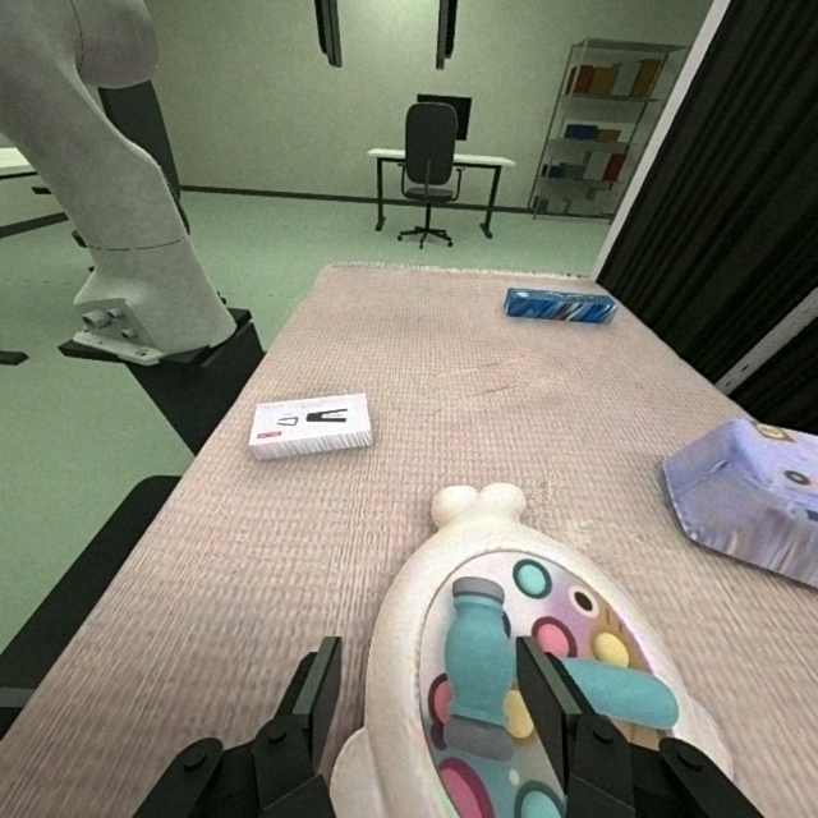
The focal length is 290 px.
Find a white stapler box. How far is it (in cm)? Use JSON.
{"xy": [329, 424], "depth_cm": 32.8}
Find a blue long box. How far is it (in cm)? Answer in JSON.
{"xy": [605, 308], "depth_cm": 57.7}
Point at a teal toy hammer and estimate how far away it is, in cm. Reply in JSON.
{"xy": [479, 605], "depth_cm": 16.3}
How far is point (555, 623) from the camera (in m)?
0.19
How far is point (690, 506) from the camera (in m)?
0.28
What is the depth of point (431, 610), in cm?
18.8
